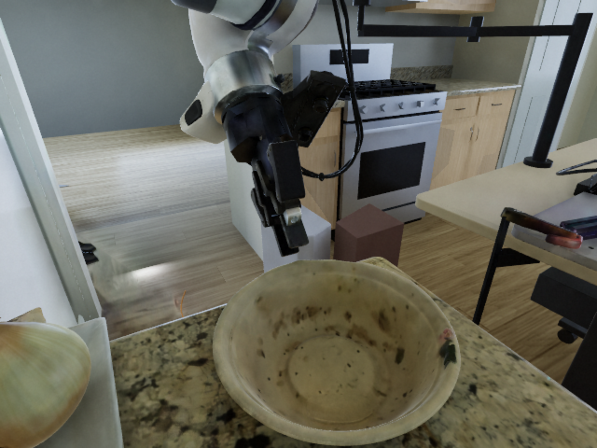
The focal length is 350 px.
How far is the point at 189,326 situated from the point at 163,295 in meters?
1.63

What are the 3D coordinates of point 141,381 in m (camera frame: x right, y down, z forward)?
(-0.147, 0.147, 0.327)

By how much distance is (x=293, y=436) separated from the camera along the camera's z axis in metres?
0.22

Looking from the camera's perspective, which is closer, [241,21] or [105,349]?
[105,349]

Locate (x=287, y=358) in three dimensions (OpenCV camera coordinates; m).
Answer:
(-0.011, 0.133, 0.346)

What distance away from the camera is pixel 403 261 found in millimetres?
2143

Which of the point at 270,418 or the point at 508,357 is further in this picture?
the point at 508,357

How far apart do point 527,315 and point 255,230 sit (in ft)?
4.96

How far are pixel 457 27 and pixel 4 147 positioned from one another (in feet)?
4.75

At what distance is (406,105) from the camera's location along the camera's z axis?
204.5 centimetres

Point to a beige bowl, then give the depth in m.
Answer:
(339,355), 0.348 m

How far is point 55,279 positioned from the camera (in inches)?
57.29

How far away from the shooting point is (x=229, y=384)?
0.839ft

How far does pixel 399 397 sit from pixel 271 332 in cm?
13.5

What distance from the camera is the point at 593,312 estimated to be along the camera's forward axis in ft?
2.85

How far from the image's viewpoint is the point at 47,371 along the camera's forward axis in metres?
0.24

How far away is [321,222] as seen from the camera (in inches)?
65.89

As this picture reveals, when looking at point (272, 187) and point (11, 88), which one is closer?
point (272, 187)
